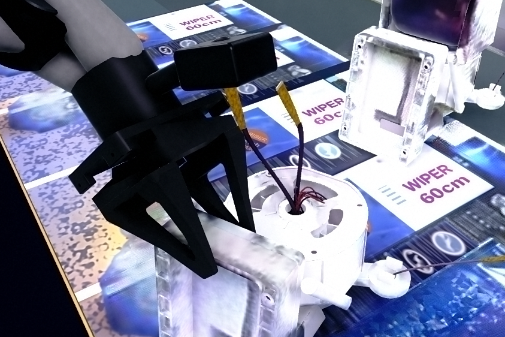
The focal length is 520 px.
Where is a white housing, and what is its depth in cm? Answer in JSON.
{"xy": [421, 9], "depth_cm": 60.4}
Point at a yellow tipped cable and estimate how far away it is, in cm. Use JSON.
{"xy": [232, 99], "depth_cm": 44.0}
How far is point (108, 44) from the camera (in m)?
0.311
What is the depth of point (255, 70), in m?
0.276
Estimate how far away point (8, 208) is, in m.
1.714
